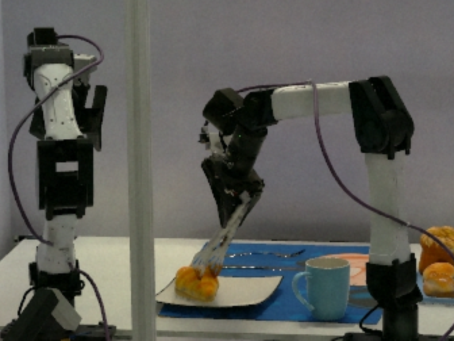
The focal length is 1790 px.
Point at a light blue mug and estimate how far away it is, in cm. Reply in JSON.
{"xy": [329, 290], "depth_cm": 330.6}
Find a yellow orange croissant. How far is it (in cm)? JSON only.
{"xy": [208, 294], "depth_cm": 340.8}
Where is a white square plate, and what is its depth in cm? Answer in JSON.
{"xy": [233, 288], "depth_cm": 351.3}
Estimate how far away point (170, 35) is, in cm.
389.4
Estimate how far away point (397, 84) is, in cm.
386.1
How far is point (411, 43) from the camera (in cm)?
383.9
